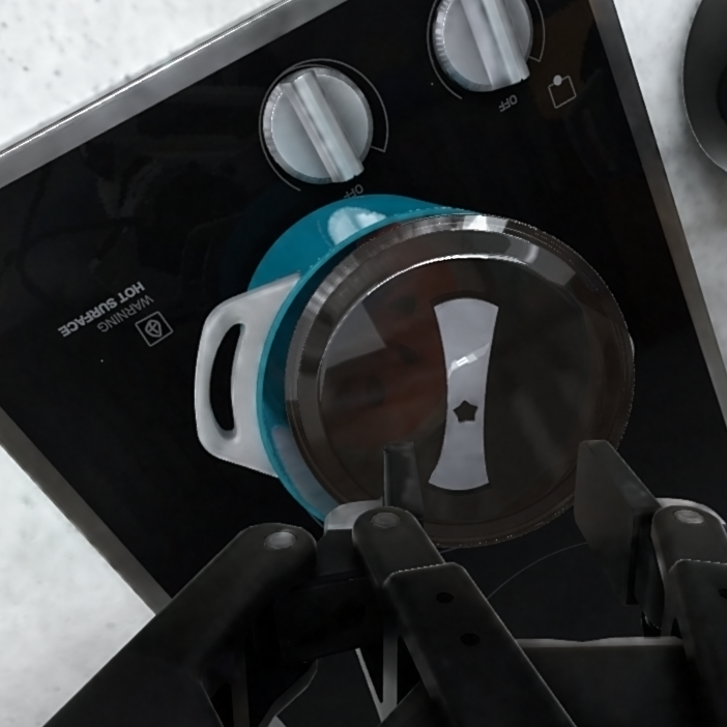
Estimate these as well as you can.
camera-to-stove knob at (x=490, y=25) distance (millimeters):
250
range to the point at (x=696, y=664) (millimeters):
84
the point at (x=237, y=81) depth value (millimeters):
253
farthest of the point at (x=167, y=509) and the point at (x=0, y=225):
point at (x=167, y=509)
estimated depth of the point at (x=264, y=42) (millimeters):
251
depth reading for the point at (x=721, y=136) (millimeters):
293
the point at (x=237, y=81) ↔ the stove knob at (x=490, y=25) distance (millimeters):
94
